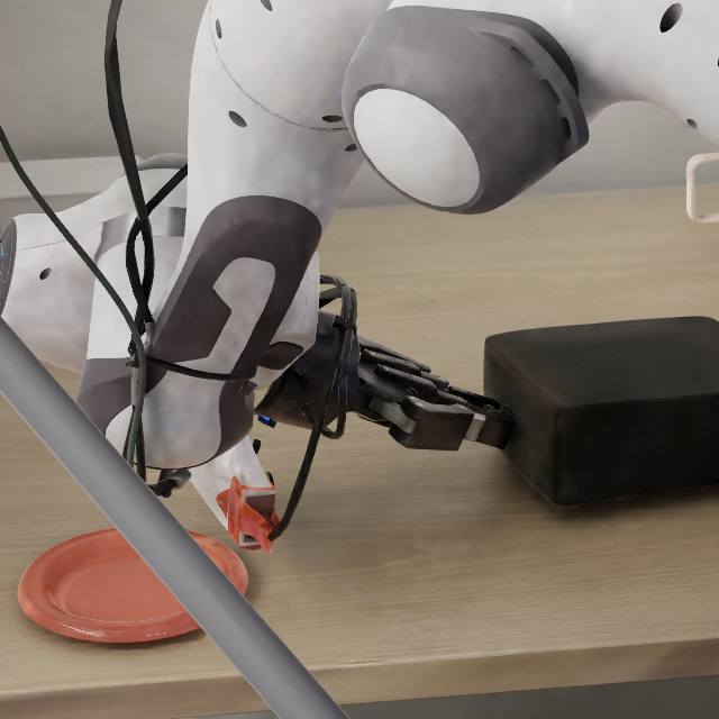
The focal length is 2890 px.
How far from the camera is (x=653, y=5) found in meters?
1.232

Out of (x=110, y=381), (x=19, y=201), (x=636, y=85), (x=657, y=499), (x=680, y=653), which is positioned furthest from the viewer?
(x=19, y=201)

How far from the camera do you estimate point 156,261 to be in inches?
64.03

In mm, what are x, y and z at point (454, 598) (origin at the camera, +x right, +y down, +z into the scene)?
(58, 145, 1759)

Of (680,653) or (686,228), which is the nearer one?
(680,653)

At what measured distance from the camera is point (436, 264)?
224.6cm

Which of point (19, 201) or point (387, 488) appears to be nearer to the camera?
point (387, 488)

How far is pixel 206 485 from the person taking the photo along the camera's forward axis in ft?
5.931

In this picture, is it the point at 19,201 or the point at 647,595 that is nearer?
the point at 647,595

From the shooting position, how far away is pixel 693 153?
240.6 cm

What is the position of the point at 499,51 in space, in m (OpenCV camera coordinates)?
(0.061, -0.135, 1.264)

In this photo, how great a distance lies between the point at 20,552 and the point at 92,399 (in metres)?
0.253

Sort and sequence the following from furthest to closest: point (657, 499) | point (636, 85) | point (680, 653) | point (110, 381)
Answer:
point (657, 499) → point (680, 653) → point (110, 381) → point (636, 85)

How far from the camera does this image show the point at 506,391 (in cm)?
187.8

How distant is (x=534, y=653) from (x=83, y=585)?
0.945 ft

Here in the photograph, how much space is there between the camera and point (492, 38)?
1265 millimetres

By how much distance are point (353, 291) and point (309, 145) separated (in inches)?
12.19

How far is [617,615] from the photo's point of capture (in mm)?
1732

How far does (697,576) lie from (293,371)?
27.7cm

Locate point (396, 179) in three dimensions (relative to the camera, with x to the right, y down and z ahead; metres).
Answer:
(0.017, -0.082, 1.314)

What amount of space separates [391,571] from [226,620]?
55.8 centimetres

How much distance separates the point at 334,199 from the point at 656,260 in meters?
0.789

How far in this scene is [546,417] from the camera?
1.821 m
